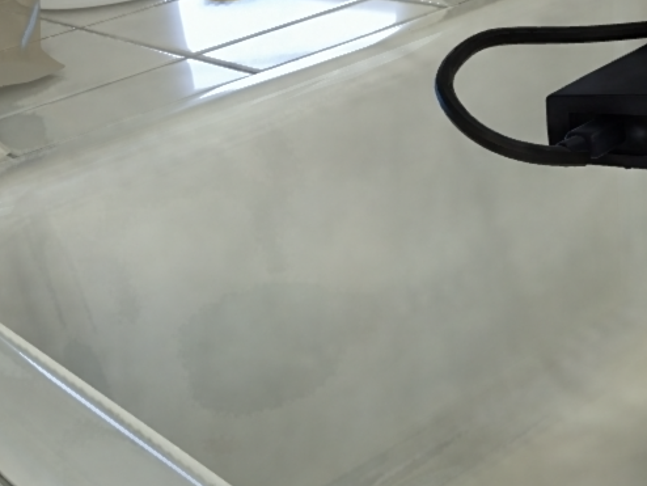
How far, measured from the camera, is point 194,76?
539 millimetres

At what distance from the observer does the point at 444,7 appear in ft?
1.932

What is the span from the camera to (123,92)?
53.2 cm

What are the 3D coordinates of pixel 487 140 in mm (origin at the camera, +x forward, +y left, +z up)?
(309, -41, 26)

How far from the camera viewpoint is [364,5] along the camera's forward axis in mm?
611

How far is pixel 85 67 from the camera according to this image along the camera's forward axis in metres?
0.579

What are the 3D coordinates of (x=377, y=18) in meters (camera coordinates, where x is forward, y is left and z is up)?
(0.584, -0.026, 0.106)

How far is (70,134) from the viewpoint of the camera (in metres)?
0.489

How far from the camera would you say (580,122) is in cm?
33.3

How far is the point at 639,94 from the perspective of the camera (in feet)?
1.035

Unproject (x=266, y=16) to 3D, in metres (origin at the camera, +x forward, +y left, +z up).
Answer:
(0.620, 0.028, 0.114)

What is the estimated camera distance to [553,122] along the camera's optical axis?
335mm
